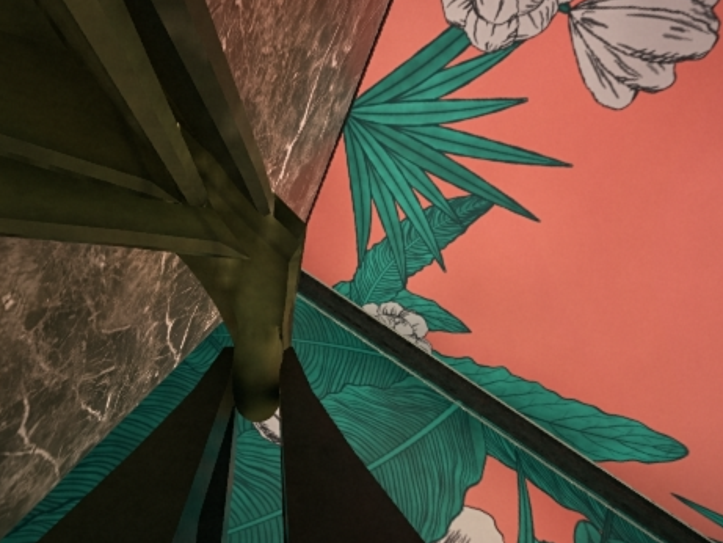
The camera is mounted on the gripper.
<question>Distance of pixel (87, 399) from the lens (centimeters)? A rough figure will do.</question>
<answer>That's 42 centimeters.</answer>
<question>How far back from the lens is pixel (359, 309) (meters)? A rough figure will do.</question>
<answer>0.83 meters from the camera.</answer>
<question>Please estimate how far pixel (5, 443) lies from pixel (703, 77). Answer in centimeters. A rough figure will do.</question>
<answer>About 66 centimeters, straight-line.</answer>
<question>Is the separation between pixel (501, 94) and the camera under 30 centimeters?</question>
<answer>No.</answer>
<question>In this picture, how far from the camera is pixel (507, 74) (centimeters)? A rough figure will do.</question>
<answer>Somewhere near 54 centimeters.</answer>
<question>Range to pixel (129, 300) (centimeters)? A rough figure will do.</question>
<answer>I'd say 39 centimeters.</answer>
